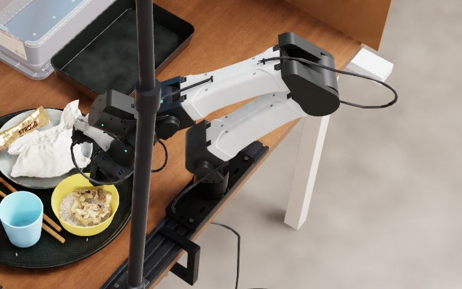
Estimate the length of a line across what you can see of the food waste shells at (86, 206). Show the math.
Actual span: about 7.2 cm
Endpoints: (69, 208), (109, 205)
Span in the image = sqrt((109 - 69)^2 + (208 - 205)^2) = 40 px
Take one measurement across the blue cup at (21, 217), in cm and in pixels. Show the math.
Actual span: about 10.2 cm
Endpoints: (21, 191), (21, 247)
Span in the image = 247 - 191 = 56 px
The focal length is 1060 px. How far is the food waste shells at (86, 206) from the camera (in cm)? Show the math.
Depth = focal length * actual span / span in the image = 1060 * 7.2 / 40 = 190.8 cm
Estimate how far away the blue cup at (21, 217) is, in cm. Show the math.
Depth = focal length * actual span / span in the image = 1060 * 10.2 / 56 = 193.1 cm
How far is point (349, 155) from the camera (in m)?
2.991
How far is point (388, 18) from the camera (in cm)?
333.3
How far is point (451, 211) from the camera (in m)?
2.900
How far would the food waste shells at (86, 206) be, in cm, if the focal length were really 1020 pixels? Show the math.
Depth = focal length * actual span / span in the image = 1020 * 7.2 / 40 = 183.6 cm
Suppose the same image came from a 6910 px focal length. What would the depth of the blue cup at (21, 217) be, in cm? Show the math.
Depth = focal length * actual span / span in the image = 6910 * 10.2 / 56 = 1258.6 cm
